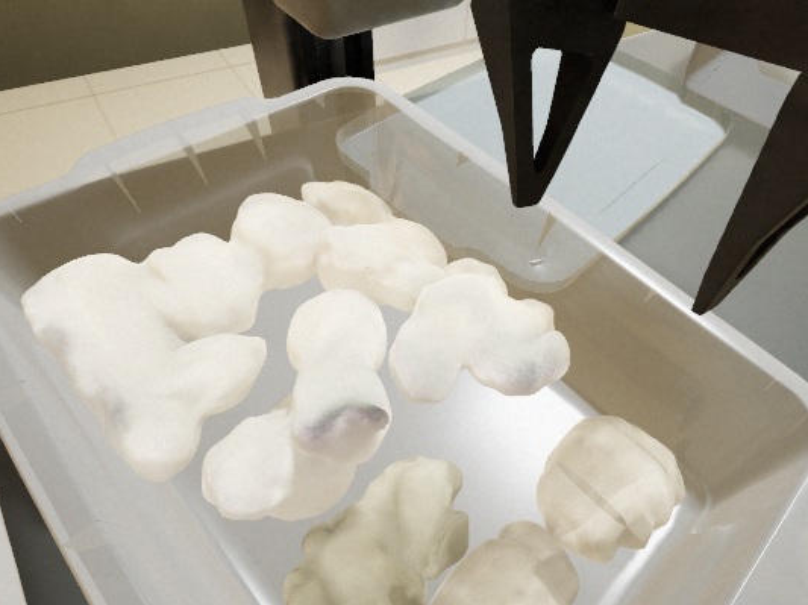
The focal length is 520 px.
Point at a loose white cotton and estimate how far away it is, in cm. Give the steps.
Position in the image: (155, 364)
Opposite edges: (79, 397), (330, 221)
Apparent size = sqrt((330 - 79)^2 + (397 - 221)^2) = 307 px
Physical size: about 16.9 cm
Distance from the camera = focal length * physical size / apparent size = 520 * 16.9 / 307 = 28.6 cm
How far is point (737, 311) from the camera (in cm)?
44.3
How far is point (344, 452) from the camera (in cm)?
24.4
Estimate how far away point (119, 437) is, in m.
0.25
